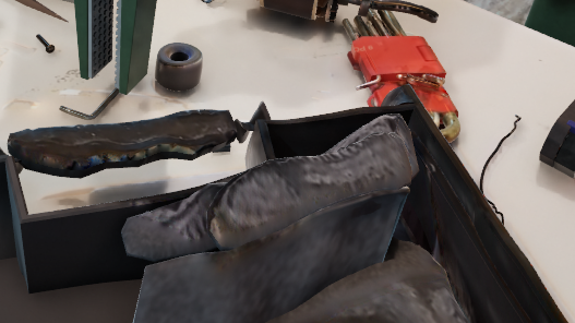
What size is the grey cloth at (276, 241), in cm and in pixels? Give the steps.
True size ≈ 12.2 cm
Edge pixels: (137, 301), (407, 186)
Size in the image = √((407 - 137)² + (301 - 186)²) = 293 px
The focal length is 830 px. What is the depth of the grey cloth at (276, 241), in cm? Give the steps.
Depth = focal length · true size / size in the image = 830 · 12.2 / 293 = 34.6 cm
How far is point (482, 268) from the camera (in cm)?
34.8
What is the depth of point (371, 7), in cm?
52.4
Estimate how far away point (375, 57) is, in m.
0.49
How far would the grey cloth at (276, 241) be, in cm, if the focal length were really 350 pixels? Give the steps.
Depth = focal length · true size / size in the image = 350 · 12.2 / 293 = 14.6 cm
